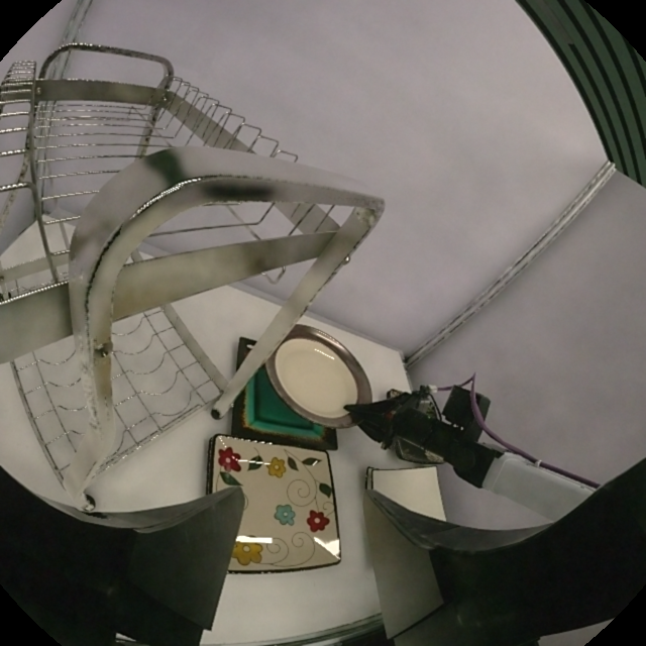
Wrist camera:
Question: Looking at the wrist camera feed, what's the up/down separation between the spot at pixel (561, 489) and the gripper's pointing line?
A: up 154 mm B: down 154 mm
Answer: B: down 154 mm

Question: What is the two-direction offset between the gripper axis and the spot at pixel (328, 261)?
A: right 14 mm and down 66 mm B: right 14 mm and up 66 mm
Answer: B: right 14 mm and up 66 mm

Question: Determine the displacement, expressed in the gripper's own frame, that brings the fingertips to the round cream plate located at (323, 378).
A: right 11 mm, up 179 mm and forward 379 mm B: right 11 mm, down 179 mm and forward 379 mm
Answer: B: right 11 mm, down 179 mm and forward 379 mm

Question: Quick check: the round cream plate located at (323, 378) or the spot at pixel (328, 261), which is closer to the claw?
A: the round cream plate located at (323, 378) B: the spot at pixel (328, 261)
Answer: B: the spot at pixel (328, 261)

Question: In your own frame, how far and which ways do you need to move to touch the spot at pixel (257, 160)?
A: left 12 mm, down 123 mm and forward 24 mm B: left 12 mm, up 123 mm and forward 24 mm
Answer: B: left 12 mm, up 123 mm and forward 24 mm

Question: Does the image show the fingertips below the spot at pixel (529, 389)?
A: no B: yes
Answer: B: yes

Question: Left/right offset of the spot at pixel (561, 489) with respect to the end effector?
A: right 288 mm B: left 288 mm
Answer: A: right 288 mm

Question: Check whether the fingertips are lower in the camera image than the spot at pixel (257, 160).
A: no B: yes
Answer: B: yes

